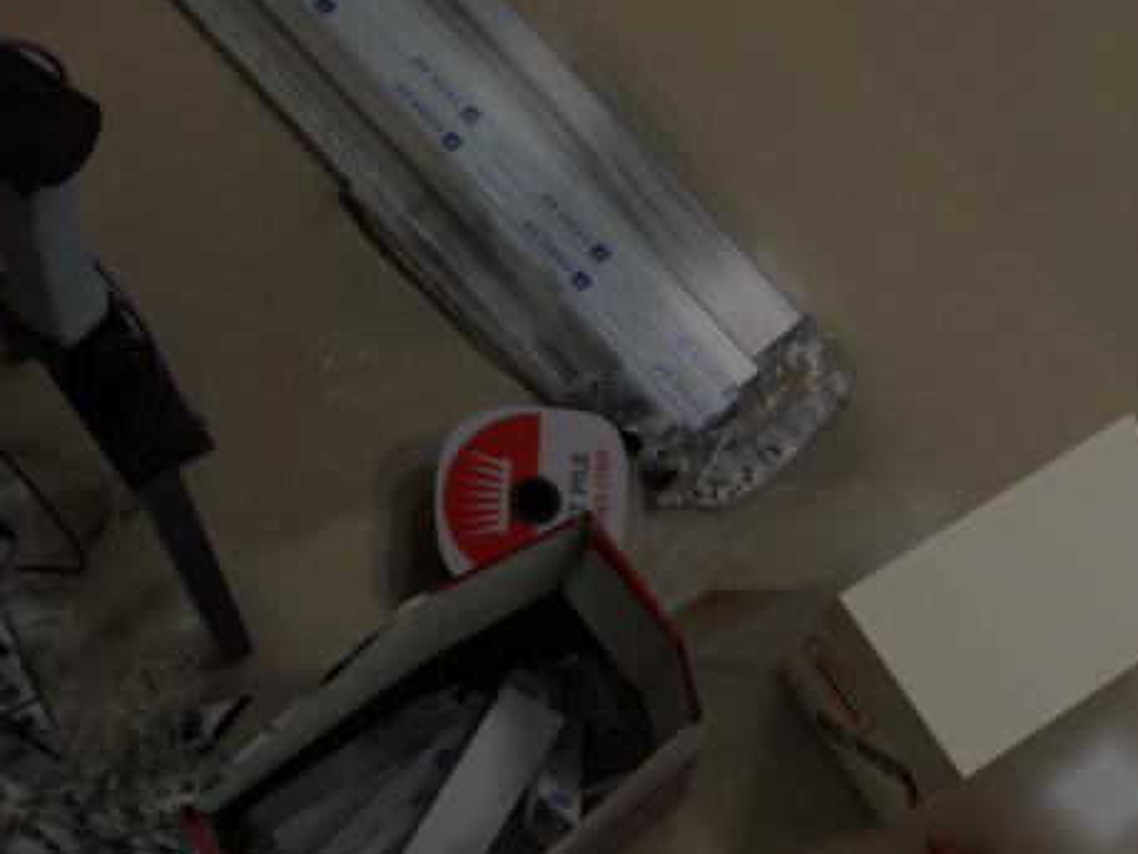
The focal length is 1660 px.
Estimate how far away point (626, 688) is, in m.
2.27
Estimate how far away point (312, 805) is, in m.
2.16
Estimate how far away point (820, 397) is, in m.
2.47
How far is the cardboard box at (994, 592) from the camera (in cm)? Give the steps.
Physical span ≈ 26.8 cm
Opposite edges: (949, 525), (1070, 707)
Span in the image = sqrt((1070 - 949)^2 + (707 - 525)^2) = 219 px
Distance from the camera = focal length * physical span / span in the image = 1660 * 26.8 / 219 = 203.1 cm
